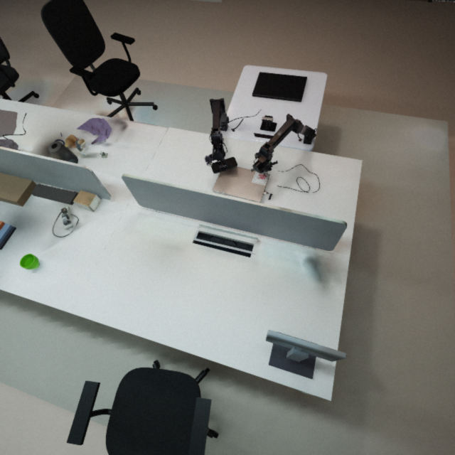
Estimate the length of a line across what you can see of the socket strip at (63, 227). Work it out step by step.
Real size ≈ 17.1 cm
Edges: (58, 237), (71, 213)
Size in pixels = √((71 − 58)² + (237 − 213)²) = 27 px
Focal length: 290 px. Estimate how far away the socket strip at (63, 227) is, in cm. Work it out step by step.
Distance = focal length × real size ÷ size in pixels = 290 × 17.1 ÷ 27 = 183.7 cm
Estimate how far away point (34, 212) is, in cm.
194.5
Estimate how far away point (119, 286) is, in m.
1.66
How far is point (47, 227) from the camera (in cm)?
188.2
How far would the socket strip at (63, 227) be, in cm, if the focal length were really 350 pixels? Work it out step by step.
Distance = focal length × real size ÷ size in pixels = 350 × 17.1 ÷ 27 = 221.7 cm
